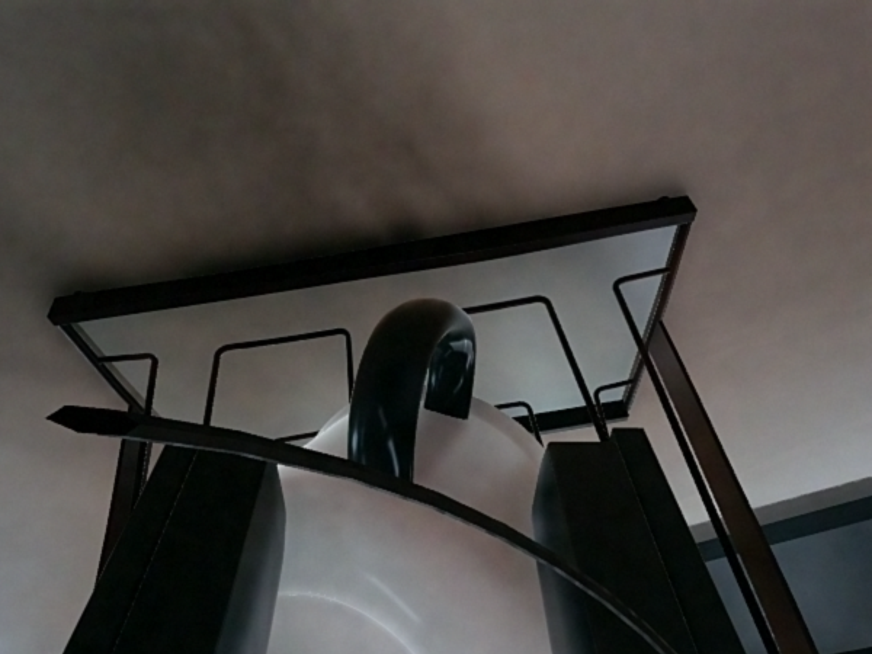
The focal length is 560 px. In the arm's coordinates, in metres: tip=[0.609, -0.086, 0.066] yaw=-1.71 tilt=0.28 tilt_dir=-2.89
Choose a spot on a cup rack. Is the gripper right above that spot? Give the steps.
Cup rack: at (253, 374)
Spot straight below the gripper: (366, 118)
Offset right in the picture: about -0.056 m
Offset up in the picture: about -0.114 m
Picture right, in the arm's axes = (cos(yaw), sin(yaw)) = (cos(-1.71), sin(-1.71)) = (-0.139, -0.990)
Picture up, in the arm's axes = (-sin(yaw), cos(yaw)) = (0.990, -0.139)
Move = offset right * picture right + offset up * picture up = -0.056 * (-0.139, -0.990) + (-0.114) * (0.990, -0.139) = (-0.105, 0.071) m
New position = tip + move = (0.609, -0.086) + (-0.105, 0.071) = (0.504, -0.015) m
Distance to move = sqrt((-0.105)^2 + 0.071^2) = 0.127 m
Lined up (within 0.02 m)? 0.127 >= 0.02, so no
